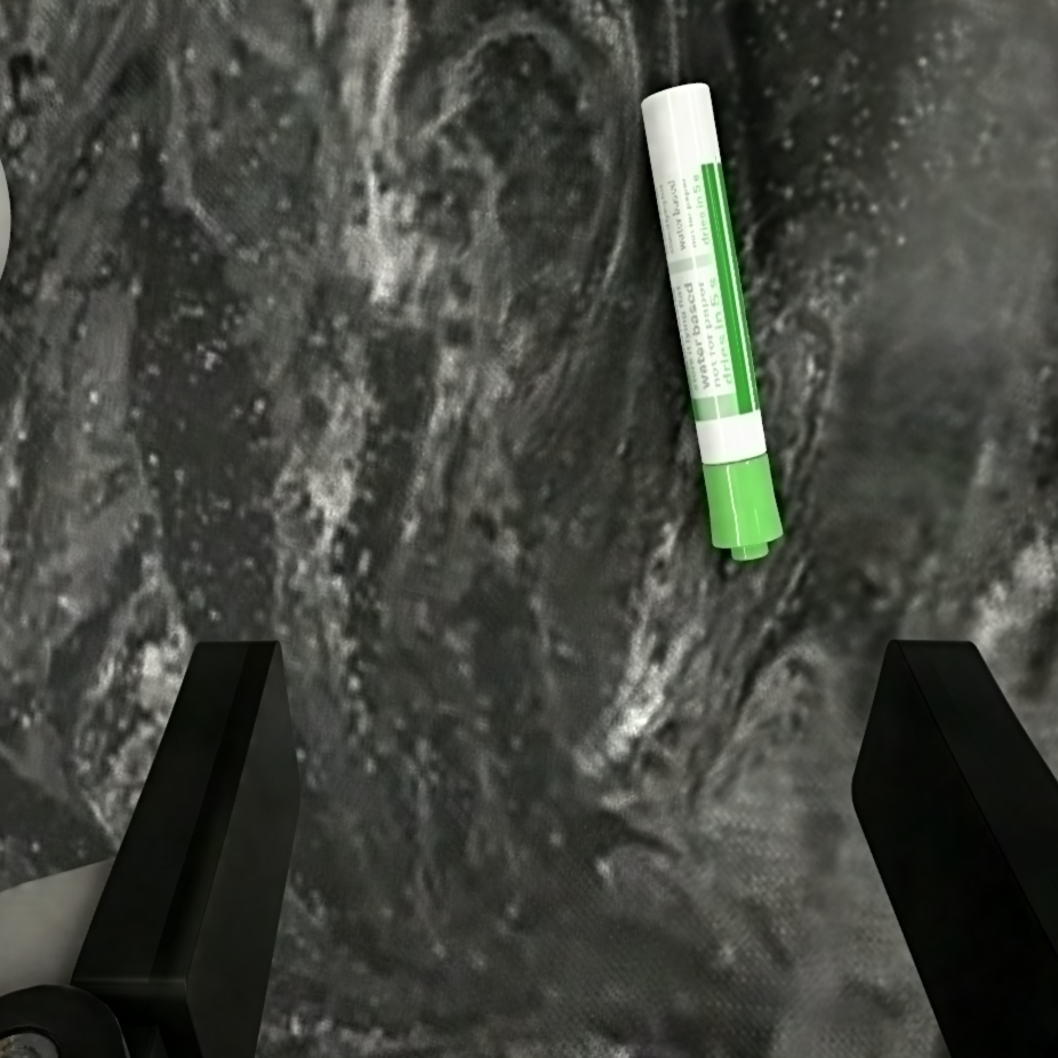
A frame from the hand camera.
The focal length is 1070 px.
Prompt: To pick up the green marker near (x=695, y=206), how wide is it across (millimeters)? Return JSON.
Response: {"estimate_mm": 17}

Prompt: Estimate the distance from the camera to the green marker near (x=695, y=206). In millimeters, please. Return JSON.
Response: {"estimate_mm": 263}

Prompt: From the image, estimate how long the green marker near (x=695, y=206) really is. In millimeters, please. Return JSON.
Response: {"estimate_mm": 92}

